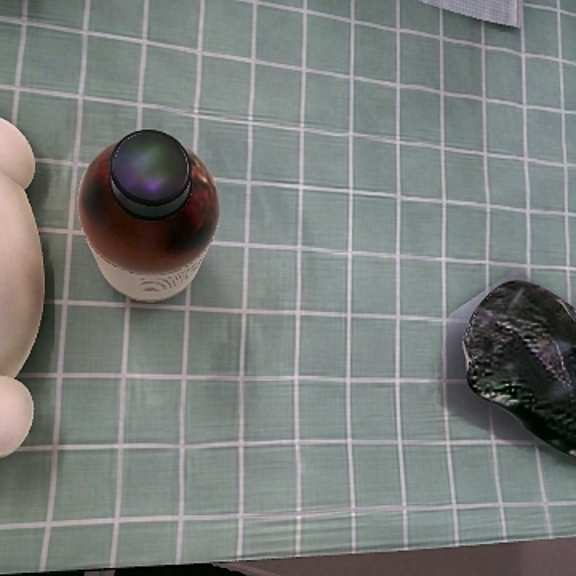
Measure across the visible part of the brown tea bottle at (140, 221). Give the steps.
True size ≈ 6.0 cm
Opposite edges: (78, 217), (217, 227)
Size in the image = √((217 − 78)² + (227 − 217)²) = 139 px
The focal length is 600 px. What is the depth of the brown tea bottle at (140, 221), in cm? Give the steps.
Depth = focal length × true size ÷ size in the image = 600 × 6.0 ÷ 139 = 25.9 cm
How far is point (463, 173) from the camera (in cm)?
48.8
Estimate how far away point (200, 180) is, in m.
0.26
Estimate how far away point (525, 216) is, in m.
0.50
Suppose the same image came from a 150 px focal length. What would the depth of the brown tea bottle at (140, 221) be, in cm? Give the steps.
Depth = focal length × true size ÷ size in the image = 150 × 6.0 ÷ 139 = 6.5 cm
